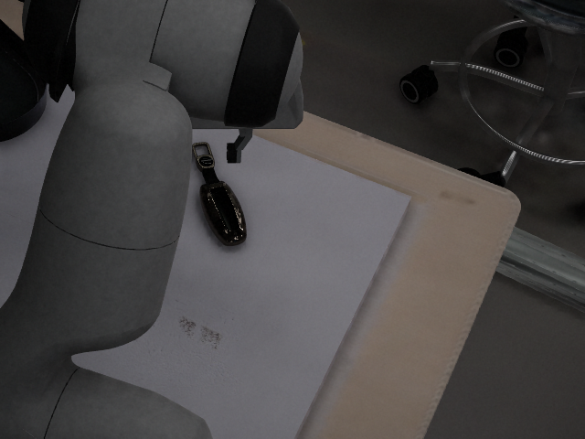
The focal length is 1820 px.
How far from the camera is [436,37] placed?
10.626 ft

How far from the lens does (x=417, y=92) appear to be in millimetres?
3096

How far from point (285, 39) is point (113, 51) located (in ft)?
0.427

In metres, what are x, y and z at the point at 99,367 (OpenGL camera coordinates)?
(-0.205, -0.156, -1.927)

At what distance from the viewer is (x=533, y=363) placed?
2.803 metres

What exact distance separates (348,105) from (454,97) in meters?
0.191

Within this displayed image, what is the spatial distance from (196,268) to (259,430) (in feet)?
0.723

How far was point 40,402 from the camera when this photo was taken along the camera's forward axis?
1.410 metres

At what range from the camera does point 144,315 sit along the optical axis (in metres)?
1.382

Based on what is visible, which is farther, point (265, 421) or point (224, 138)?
point (224, 138)

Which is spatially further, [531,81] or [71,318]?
[531,81]

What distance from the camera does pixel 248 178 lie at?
2122 mm

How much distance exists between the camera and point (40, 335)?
1374 millimetres

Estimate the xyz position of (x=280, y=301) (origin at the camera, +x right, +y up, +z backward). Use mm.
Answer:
(-14, -91, -2014)

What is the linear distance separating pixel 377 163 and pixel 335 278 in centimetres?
20.7

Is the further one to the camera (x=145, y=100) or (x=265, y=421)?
(x=265, y=421)

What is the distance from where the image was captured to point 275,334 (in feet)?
6.510
